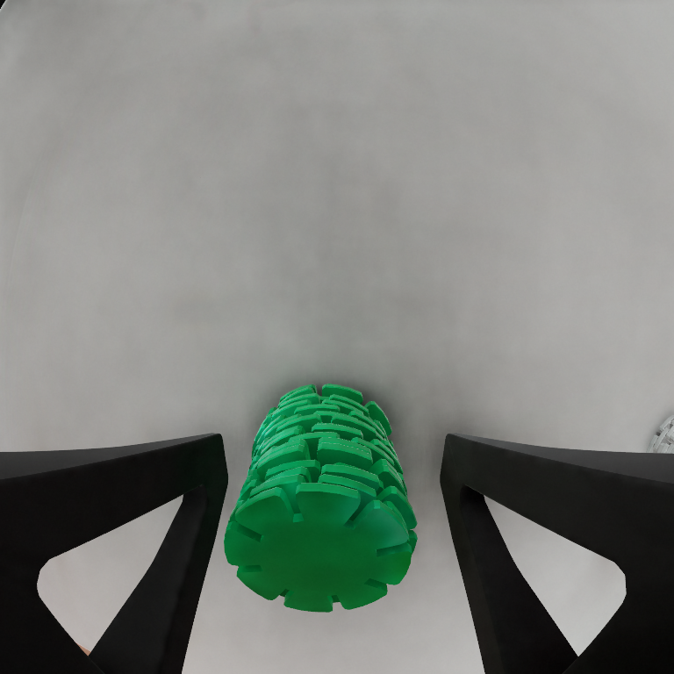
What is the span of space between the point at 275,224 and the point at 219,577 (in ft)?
0.407

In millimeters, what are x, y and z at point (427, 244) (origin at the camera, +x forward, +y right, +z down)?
(81, 22, -23)

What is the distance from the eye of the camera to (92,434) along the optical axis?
3.68 inches

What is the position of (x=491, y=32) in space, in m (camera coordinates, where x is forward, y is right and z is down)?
(0.068, 0.046, -0.090)

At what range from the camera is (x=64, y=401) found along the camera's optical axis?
92 mm

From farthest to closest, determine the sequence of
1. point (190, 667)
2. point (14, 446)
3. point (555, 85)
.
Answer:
point (190, 667), point (14, 446), point (555, 85)

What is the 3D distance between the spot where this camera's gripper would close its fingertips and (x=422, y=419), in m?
0.027

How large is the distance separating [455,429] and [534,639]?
60mm

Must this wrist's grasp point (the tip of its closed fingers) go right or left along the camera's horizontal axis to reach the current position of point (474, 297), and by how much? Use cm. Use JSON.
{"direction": "right", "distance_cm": 3.6}

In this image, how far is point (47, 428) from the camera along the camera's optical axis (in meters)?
0.094

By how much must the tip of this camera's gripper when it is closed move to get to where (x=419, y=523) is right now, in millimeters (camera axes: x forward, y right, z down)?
(16, 27, 29)

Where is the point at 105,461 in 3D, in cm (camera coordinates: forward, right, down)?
(3.6, -2.9, 1.6)

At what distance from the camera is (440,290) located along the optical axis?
0.274 ft

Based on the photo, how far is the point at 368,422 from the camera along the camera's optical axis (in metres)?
0.075

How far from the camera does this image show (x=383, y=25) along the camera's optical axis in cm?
6.9

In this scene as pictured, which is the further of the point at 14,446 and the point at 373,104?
the point at 14,446

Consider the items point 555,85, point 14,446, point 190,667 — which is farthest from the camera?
point 190,667

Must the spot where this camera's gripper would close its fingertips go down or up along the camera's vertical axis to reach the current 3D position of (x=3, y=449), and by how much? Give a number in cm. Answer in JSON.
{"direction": "down", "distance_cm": 2.0}

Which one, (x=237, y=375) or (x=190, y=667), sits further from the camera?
(x=190, y=667)

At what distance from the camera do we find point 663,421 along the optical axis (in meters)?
0.091

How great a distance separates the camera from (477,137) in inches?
2.97

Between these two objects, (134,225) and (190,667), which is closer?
(134,225)

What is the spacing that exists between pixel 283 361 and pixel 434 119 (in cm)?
7.4

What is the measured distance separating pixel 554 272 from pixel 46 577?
27.8 cm

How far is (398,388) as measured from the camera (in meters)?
0.088

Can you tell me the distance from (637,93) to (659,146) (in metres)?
0.021
